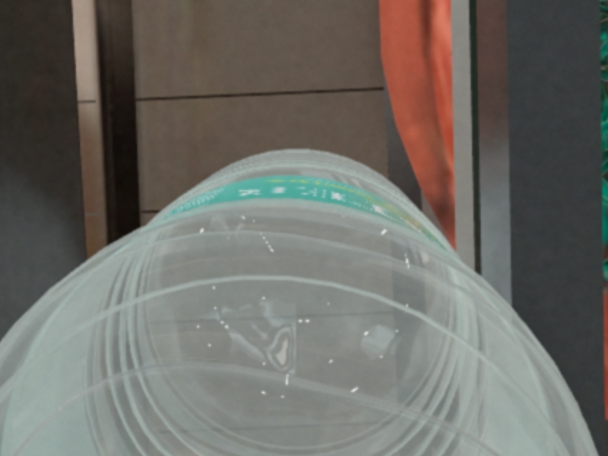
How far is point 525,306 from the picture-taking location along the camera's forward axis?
10.29 inches

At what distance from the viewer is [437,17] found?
43.1cm

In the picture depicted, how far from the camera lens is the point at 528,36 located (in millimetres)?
256

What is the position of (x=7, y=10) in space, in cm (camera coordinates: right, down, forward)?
(-7.0, -5.2, 29.7)

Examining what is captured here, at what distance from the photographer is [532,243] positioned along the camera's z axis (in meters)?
0.260

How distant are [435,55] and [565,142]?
0.177 meters

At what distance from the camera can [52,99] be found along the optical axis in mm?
343

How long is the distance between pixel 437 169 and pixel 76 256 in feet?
0.405

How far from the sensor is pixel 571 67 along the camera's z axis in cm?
25.7

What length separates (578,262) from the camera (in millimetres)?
260

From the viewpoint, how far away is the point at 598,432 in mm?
264

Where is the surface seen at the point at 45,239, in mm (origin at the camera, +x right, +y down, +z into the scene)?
(-67, 3, 327)

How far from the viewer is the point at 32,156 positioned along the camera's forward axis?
0.316 m

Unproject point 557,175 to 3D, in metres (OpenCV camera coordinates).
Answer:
(0.052, -0.011, 0.259)

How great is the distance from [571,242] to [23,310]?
13.0cm
